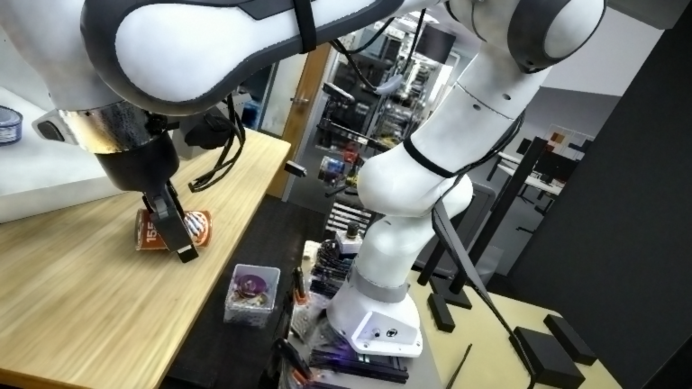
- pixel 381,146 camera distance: 1234 mm
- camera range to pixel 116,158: 349 mm
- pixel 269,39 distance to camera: 261 mm
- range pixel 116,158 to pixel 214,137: 98 mm
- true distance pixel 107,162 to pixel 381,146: 966 mm
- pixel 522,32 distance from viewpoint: 370 mm
